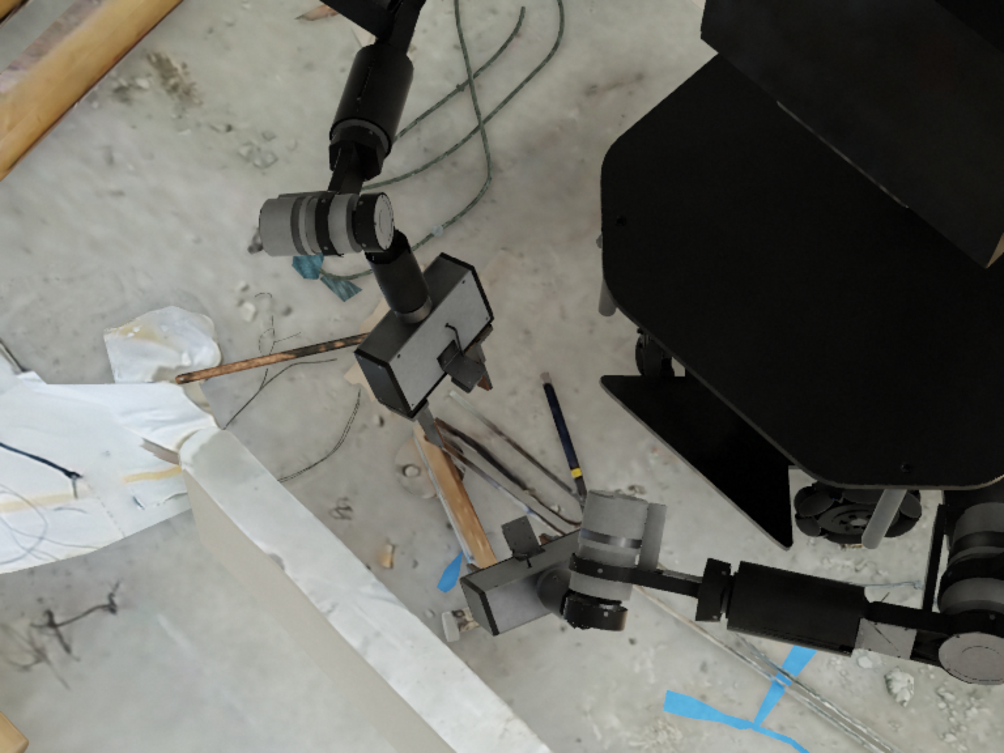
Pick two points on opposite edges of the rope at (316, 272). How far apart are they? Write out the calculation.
True size: about 8.0 cm
Opposite edges: (291, 264), (356, 285)
Size in pixels = sqrt((356 - 291)^2 + (285 - 264)^2) = 68 px
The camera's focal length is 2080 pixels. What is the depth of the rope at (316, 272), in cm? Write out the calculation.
Distance = focal length * true size / size in pixels = 2080 * 8.0 / 68 = 244.7 cm
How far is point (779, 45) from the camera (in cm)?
175.8
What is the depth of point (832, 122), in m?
1.776
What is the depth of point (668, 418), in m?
2.225
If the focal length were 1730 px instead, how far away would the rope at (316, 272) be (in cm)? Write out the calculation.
Distance = focal length * true size / size in pixels = 1730 * 8.0 / 68 = 203.5 cm
